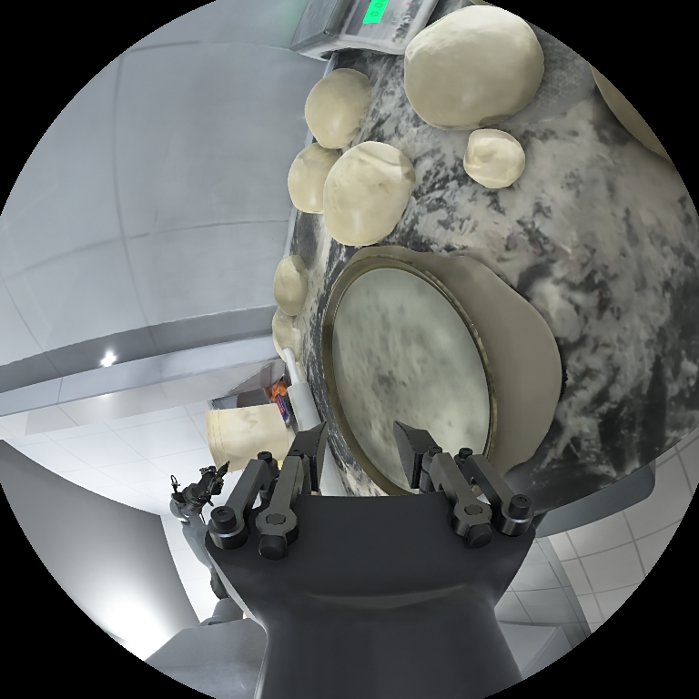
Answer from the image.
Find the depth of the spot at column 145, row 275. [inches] roughly 22.2 in
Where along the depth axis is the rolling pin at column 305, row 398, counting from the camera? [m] roughly 0.717 m
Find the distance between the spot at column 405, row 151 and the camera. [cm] roughly 26.8 cm
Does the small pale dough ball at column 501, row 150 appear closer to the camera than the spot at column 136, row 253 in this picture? yes
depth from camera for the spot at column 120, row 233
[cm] roughly 43.6 cm
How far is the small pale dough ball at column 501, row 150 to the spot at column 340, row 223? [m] roughly 0.234 m
